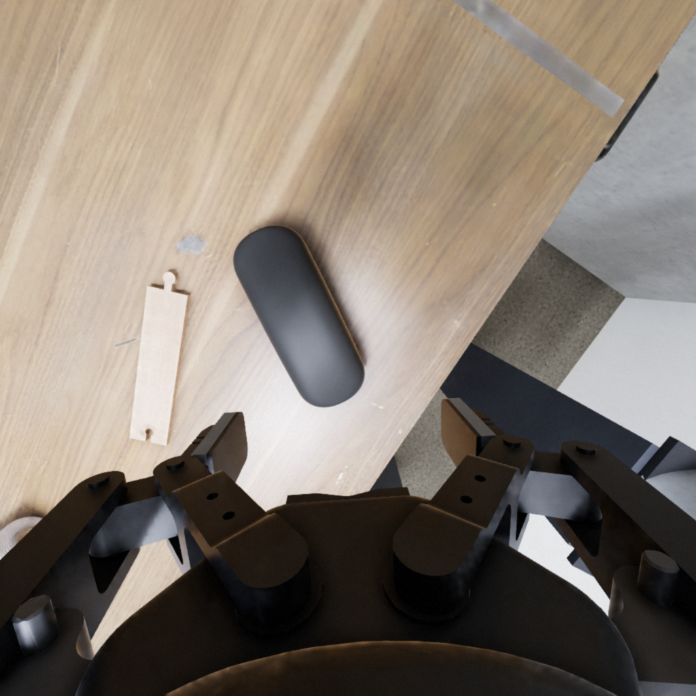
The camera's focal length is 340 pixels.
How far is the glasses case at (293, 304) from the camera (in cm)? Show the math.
Actual size ≈ 15.9 cm
Opposite edges: (256, 229), (342, 402)
Size in the image = √((342 − 256)² + (402 − 229)²) = 193 px
Depth = focal length × actual size ÷ size in the image = 340 × 15.9 ÷ 193 = 28.0 cm
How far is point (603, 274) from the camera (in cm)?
111.2
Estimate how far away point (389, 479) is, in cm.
108.5
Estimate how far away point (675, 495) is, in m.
0.323
